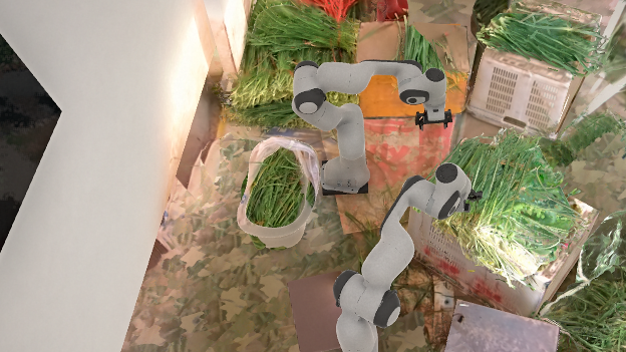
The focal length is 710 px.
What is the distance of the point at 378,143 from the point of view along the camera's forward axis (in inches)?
128.93

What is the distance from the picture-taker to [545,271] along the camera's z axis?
249.1 cm

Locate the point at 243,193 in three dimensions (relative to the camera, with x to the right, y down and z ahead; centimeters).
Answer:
(-28.4, 6.9, 287.9)

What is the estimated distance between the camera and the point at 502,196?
8.230 ft

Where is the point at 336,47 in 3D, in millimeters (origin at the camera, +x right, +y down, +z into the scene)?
(111, -607, 3341)

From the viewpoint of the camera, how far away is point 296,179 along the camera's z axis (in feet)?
9.486

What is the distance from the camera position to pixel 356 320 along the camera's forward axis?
6.976 feet

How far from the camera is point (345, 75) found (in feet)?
8.402

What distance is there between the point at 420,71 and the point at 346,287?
3.209 ft

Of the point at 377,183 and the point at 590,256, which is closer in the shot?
the point at 590,256

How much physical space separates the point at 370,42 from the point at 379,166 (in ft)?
1.860

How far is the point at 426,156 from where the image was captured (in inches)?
126.40

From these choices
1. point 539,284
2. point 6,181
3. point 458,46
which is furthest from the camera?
point 458,46

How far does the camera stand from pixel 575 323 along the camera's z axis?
266.3 cm

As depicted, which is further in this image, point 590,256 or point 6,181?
point 590,256

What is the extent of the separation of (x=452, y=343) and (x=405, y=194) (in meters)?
0.597

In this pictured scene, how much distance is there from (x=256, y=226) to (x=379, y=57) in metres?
0.982

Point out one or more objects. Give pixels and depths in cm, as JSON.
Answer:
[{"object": "whitish container", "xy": [272, 148], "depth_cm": 284.7}, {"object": "chives", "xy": [419, 54], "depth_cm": 308.6}, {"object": "white plastic crate", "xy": [517, 79], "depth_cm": 303.1}, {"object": "green onions", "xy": [556, 47], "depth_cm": 300.0}]
